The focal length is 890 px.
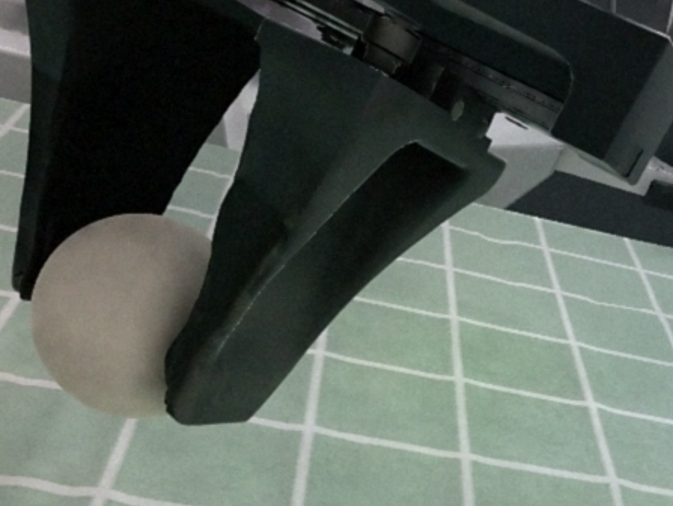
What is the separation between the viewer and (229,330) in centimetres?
15.2

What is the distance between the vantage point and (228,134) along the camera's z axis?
572mm

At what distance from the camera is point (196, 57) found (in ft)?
0.617

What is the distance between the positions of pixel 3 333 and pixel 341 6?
0.178 meters

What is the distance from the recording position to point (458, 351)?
312 millimetres

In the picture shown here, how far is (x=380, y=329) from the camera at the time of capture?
1.037 ft

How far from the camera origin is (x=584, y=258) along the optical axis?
1.328ft

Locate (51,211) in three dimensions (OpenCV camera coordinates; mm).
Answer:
(-53, -7, 179)

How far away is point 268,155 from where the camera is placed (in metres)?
0.141

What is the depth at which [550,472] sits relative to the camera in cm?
26.3

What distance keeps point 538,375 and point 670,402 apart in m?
0.052

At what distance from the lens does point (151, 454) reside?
24.0 cm

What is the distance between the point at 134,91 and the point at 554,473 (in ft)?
0.543

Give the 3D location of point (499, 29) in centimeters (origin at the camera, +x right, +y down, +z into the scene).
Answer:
(2.5, -3.4, 13.8)

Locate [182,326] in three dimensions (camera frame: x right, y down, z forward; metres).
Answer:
(-0.027, 0.014, 0.164)
